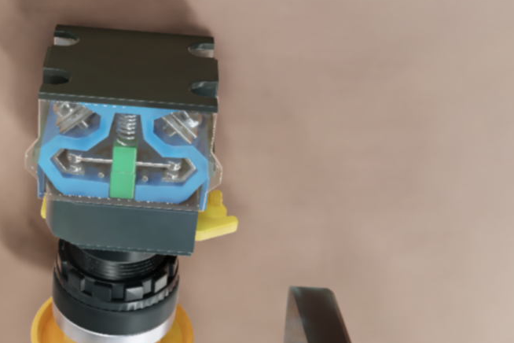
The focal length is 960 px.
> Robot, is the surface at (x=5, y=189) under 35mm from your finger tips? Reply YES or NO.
NO
